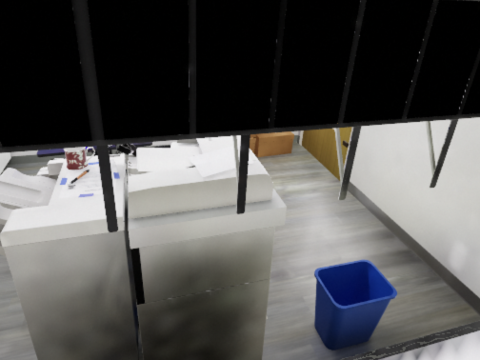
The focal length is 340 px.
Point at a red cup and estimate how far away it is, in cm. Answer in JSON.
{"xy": [79, 157], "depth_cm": 154.1}
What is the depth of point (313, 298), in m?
2.182
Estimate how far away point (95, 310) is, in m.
1.397
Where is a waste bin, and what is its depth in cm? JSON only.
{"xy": [359, 313], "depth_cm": 175.0}
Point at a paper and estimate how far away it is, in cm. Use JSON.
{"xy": [210, 165], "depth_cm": 133.5}
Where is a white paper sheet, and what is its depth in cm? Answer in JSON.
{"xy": [85, 188], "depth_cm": 142.2}
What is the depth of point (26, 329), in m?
1.905
